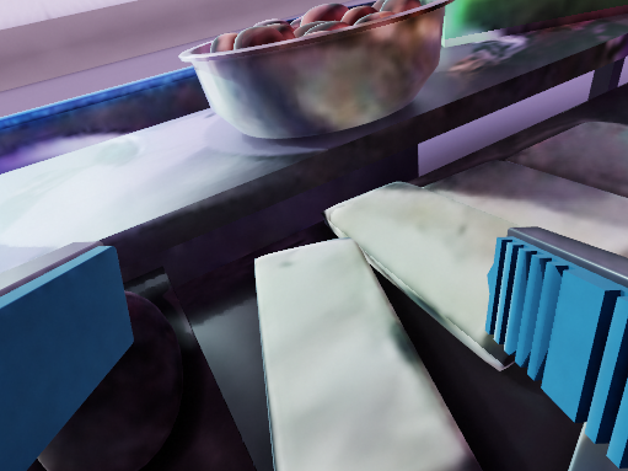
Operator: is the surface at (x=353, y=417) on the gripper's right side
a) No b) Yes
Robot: b
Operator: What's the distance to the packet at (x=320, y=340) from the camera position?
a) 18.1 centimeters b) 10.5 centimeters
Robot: a
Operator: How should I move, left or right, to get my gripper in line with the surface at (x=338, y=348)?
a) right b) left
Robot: a
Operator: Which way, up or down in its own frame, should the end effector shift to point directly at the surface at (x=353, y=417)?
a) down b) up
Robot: a
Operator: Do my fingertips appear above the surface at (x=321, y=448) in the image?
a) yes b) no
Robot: a
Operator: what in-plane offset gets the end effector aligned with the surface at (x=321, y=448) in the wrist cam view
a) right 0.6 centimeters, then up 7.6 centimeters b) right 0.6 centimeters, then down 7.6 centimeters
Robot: b
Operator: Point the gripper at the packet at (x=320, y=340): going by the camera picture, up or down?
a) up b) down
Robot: b
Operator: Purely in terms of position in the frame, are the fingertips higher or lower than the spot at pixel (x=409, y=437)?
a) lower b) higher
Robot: b
